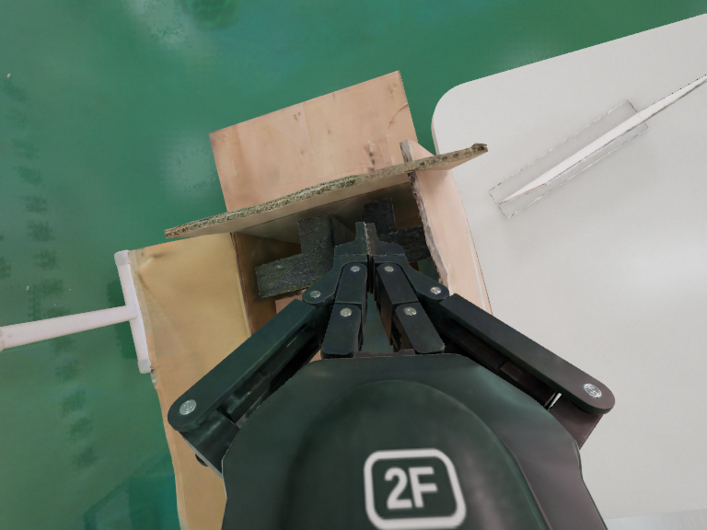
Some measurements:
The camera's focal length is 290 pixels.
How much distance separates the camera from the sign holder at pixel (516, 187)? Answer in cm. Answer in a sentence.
The camera is 37.3 cm from the sign holder at pixel (516, 187).
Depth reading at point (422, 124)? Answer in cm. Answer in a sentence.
Point (422, 124) sits about 100.8 cm away.
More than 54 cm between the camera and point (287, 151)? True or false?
True.
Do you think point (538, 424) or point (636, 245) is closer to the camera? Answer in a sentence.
The closer one is point (538, 424).
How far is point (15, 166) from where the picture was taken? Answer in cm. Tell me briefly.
Close to 120.8 cm.
